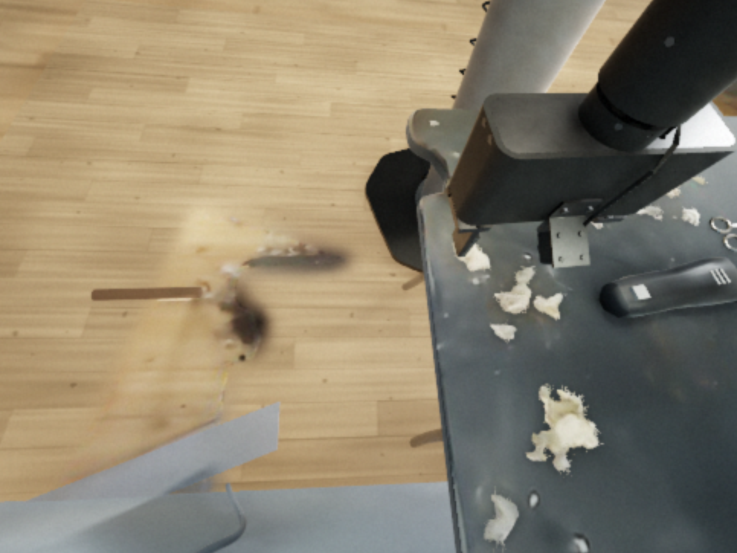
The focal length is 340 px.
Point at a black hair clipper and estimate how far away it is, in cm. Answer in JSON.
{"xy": [687, 277], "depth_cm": 35.6}
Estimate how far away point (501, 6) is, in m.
0.577
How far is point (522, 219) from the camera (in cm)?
23.3
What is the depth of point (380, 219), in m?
1.126
